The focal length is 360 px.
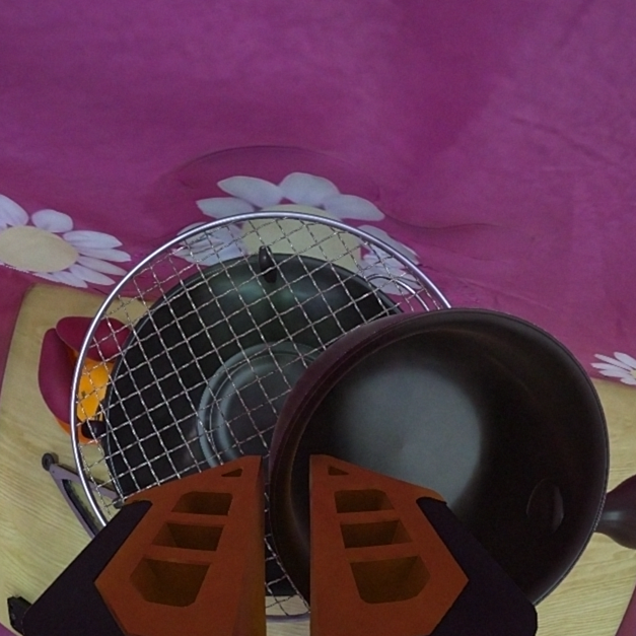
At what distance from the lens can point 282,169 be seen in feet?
0.56

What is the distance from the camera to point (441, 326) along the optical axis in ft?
0.29

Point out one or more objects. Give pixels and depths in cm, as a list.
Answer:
- round wire grill (191,232): 22.2 cm

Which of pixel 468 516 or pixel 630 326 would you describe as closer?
pixel 468 516

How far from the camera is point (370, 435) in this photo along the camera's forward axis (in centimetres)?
15.5

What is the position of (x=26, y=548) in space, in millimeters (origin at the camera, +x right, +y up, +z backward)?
(-411, -326, -309)

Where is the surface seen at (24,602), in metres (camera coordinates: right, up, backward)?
(-0.433, -0.424, -0.276)

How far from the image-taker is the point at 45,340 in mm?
344

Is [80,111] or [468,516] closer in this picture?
[80,111]

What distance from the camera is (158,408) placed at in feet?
0.84

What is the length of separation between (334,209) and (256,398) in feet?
0.55

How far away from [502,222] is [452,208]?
0.092 feet

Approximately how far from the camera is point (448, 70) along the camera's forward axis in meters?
0.09

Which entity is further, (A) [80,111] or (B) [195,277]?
(B) [195,277]

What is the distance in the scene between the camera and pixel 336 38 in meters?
0.09

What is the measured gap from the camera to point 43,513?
1.067ft

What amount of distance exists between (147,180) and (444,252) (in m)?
0.17

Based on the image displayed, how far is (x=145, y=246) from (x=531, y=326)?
256mm
